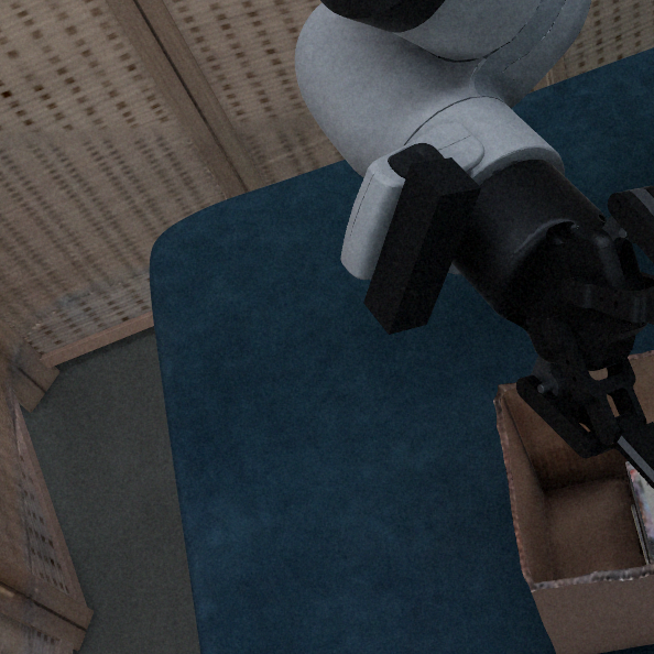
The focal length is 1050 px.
<question>What's the 3D distance the point at x=144, y=251 to the point at x=41, y=488?</question>
<answer>0.42 m</answer>
<question>For the point at x=579, y=507 and the point at x=237, y=86, whose distance to the camera is larger?</question>
<answer>the point at x=237, y=86</answer>
<question>I want the one farther from the camera, the point at x=144, y=251 or the point at x=360, y=250.</question>
<answer>the point at x=144, y=251</answer>
<question>Looking at this photo, what's the depth of the point at x=104, y=122?</question>
<answer>1.51 m</answer>
<question>Work out how far the point at x=91, y=167 is from the camera's viewpoint.</question>
<answer>1.57 m</answer>
<question>So is the point at x=41, y=488 further from the camera than 1 m, would you say? True or false?</question>
<answer>true</answer>
